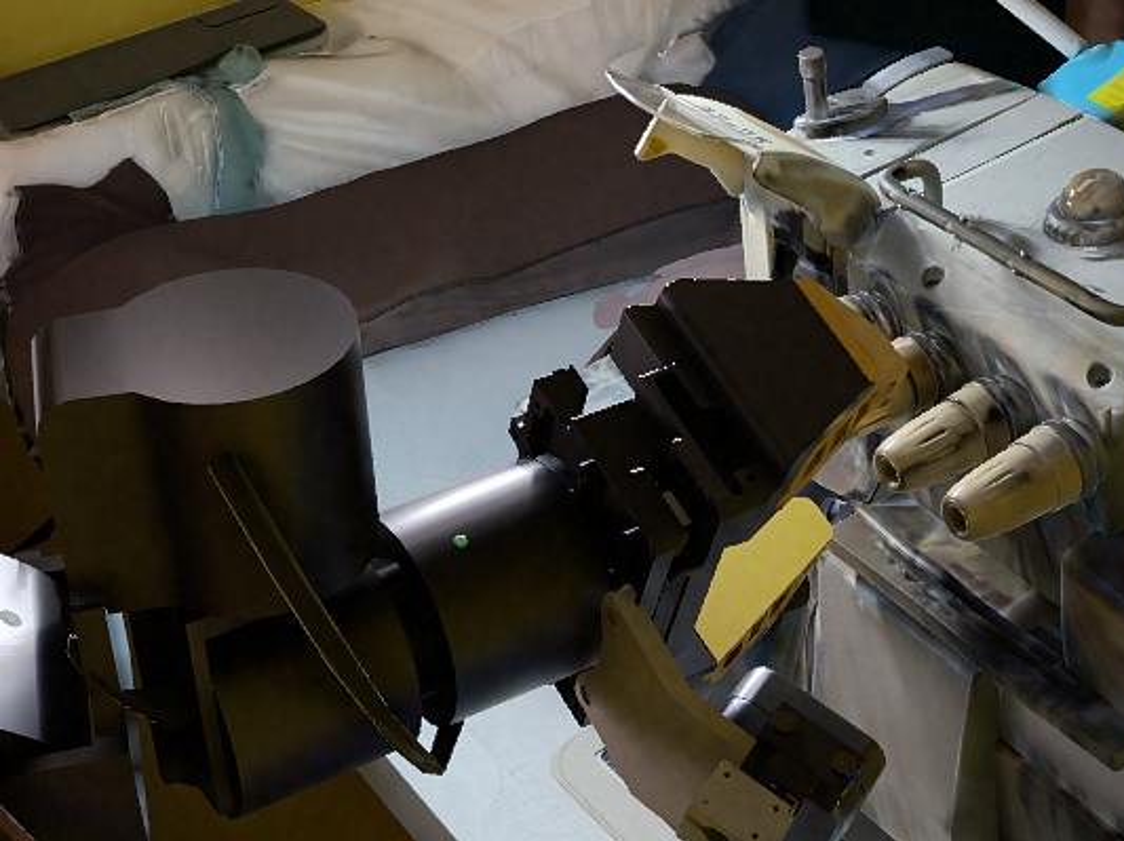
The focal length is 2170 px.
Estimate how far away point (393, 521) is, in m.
0.535
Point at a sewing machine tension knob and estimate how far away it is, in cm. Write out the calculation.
Position in the image: (937, 454)
Edge pixels: (881, 480), (999, 410)
Span in the image = √((999 - 881)² + (480 - 410)²) = 137 px
Actual span ≈ 3.7 cm
Distance = focal length · actual span / span in the image = 2170 · 3.7 / 137 = 58.6 cm
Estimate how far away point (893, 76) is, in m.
0.700
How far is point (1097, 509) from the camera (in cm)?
59.2
